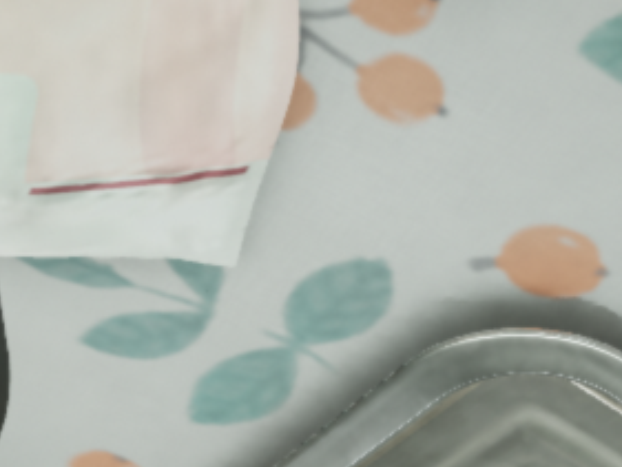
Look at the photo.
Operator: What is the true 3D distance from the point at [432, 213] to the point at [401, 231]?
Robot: 1.0 cm.
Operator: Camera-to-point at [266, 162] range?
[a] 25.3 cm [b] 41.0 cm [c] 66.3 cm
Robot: b
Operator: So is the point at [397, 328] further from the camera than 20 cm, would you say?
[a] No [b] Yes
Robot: b
